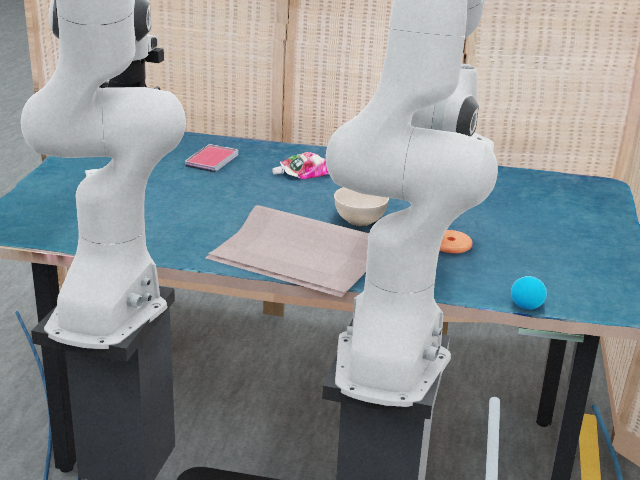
the blue ball at (527, 287) distance to camera: 170 cm
farther object (the placemat at (293, 256) | the red flat case at (202, 159)): The red flat case
depth to the crumpled pouch at (296, 166): 223 cm
farther of the surface at (604, 435) and the surface at (342, 310): The surface at (342, 310)
point-to-point distance the surface at (389, 367)–the red flat case at (202, 159): 100 cm
the surface at (506, 243) depth value: 197 cm
